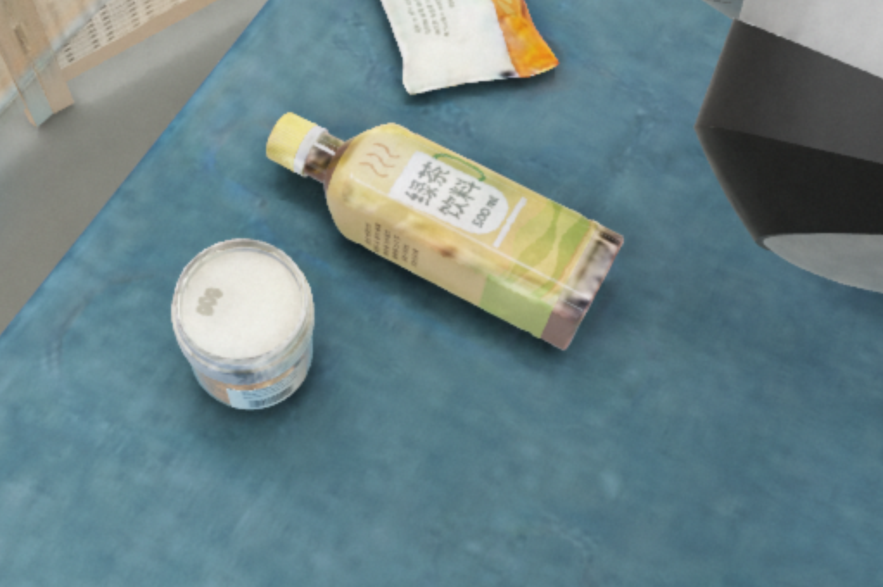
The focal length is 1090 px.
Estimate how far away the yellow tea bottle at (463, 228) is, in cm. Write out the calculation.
True size ≈ 18.5 cm
Edge pixels: (299, 146), (595, 294)
Apparent size = sqrt((595 - 299)^2 + (294 - 146)^2) = 331 px
Distance from the camera = focal length * true size / apparent size = 1090 * 18.5 / 331 = 60.9 cm
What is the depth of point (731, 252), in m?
0.640
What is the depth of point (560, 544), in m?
0.566
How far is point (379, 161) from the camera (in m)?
0.597
